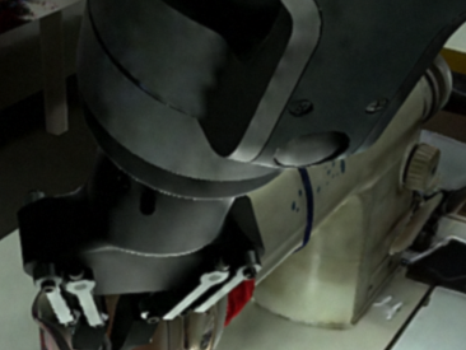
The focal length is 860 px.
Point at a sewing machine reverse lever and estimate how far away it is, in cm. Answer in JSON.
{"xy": [425, 208], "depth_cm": 80.8}
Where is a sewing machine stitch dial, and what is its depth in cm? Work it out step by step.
Pixel: (414, 161)
Edges: (413, 189), (425, 142)
Size in pixels = sqrt((425 - 413)^2 + (189 - 142)^2) = 49 px
Actual size: about 4.3 cm
Distance = focal length * actual size / size in pixels = 860 * 4.3 / 49 = 75.5 cm
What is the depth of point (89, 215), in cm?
29.7
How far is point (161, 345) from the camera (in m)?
0.503
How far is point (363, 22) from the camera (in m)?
0.151
